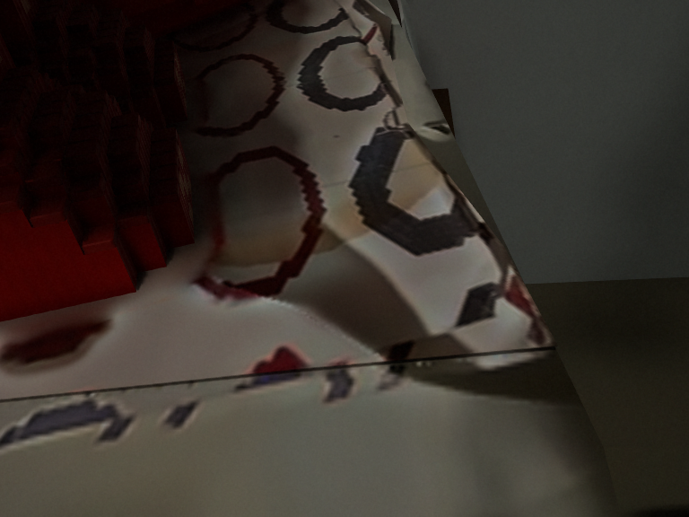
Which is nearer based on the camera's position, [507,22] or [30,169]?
[30,169]

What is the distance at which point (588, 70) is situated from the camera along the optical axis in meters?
0.88

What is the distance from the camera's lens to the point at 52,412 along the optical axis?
12.4 cm

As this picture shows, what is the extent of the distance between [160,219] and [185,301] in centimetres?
2.3

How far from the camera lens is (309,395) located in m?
0.12

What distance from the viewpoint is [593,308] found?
43.16 inches

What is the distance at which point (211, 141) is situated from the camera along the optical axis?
0.20m

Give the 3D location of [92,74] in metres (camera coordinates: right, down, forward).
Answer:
(-0.074, -0.054, 0.186)

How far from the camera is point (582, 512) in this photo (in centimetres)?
9.7

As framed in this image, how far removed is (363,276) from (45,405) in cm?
7.1

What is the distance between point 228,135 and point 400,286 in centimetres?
9.2

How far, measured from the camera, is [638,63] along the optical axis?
2.856ft

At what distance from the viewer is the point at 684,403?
3.042ft

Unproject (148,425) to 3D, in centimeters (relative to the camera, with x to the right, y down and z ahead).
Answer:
(-3.7, 3.2, 11.9)

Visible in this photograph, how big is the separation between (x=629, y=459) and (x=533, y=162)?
1.539 feet

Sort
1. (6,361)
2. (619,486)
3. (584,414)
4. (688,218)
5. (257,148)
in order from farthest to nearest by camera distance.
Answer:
(688,218) > (619,486) > (257,148) > (6,361) > (584,414)

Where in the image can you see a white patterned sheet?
(309, 216)

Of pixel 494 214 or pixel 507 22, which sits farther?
pixel 494 214
